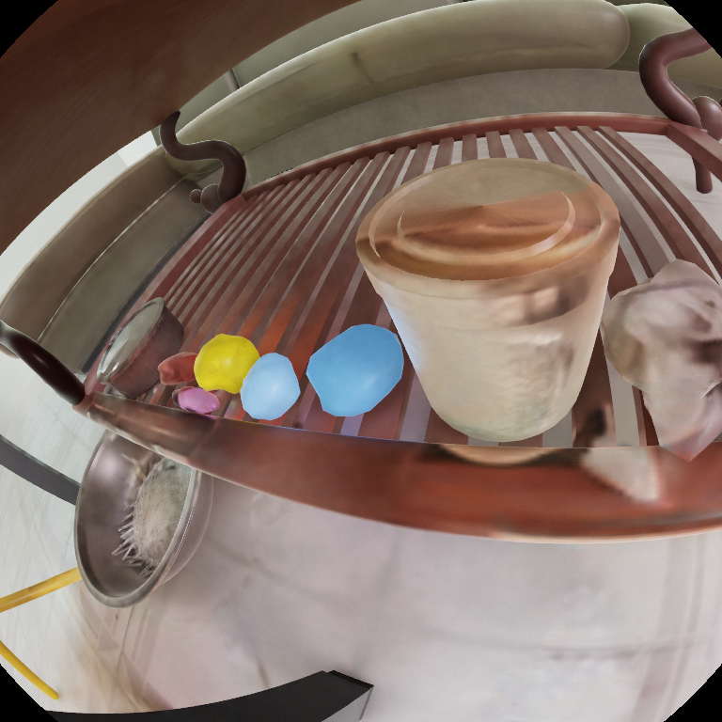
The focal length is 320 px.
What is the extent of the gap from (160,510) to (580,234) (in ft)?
1.55

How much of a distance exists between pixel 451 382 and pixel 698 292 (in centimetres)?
13.8

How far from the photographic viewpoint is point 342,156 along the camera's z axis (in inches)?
20.56

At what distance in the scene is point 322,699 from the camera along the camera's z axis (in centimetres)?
12.4

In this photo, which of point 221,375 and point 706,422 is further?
point 221,375

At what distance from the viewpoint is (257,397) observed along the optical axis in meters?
0.19

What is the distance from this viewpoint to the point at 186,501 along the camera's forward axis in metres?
0.24

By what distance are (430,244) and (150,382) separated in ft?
1.08

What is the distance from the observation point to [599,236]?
0.07m

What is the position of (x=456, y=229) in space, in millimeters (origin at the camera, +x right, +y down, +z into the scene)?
(31, -42, 96)

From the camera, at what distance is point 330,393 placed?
0.577 ft

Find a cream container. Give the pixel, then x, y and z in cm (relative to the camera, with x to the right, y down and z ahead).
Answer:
(471,261), at (3.1, -2.8, 8.6)

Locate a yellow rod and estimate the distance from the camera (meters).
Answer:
[64, 576], 0.291 meters

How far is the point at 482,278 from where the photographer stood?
0.08 meters

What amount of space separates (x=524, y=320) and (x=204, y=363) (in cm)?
19.5

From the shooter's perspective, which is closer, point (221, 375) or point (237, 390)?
point (221, 375)

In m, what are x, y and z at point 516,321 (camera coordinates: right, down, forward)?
(0.041, -0.010, 0.079)

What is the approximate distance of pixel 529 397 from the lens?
11.0 cm

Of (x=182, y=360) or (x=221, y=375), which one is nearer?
(x=221, y=375)
